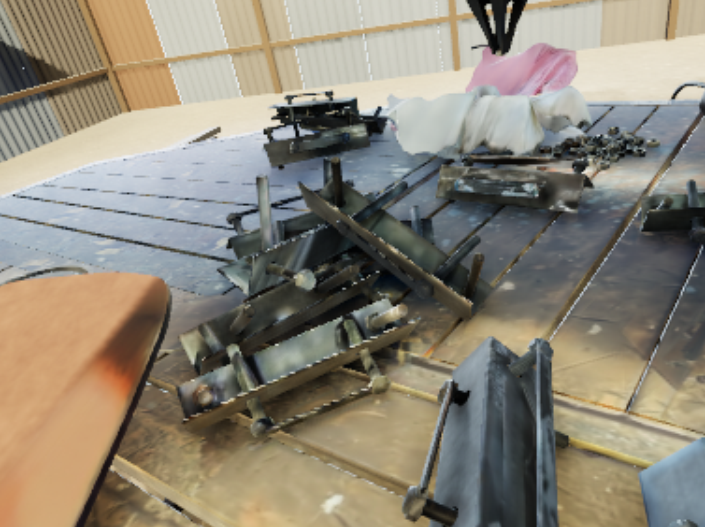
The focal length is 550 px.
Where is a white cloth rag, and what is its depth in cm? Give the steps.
Position in the image: (457, 133)
Endpoints: (389, 108), (581, 94)
Span in the image = √((581 − 389)² + (108 − 94)²) = 193 px
Physical span ≈ 24.4 cm
Distance = focal length × physical span / span in the image = 550 × 24.4 / 193 = 69.5 cm
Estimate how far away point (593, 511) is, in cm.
24.4
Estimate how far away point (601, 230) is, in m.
0.474
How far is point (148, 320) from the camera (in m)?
0.322
